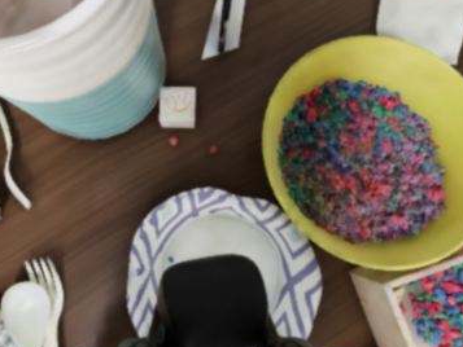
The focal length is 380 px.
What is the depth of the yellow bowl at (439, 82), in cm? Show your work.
Physical size ≈ 17.6 cm
Opposite edges: (302, 231), (460, 73)
Size in the image = √((460 − 302)² + (231 − 73)²) = 223 px
Depth = focal length × physical size / size in the image = 380 × 17.6 / 223 = 30.0 cm
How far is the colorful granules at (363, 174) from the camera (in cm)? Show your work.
Physical size ≈ 13.9 cm
Opposite edges: (336, 79), (382, 240)
Size in the image = √((382 − 336)² + (240 − 79)²) = 167 px
Depth = focal length × physical size / size in the image = 380 × 13.9 / 167 = 31.6 cm
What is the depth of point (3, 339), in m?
0.299
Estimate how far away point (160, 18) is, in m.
0.374
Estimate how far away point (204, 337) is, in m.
0.161
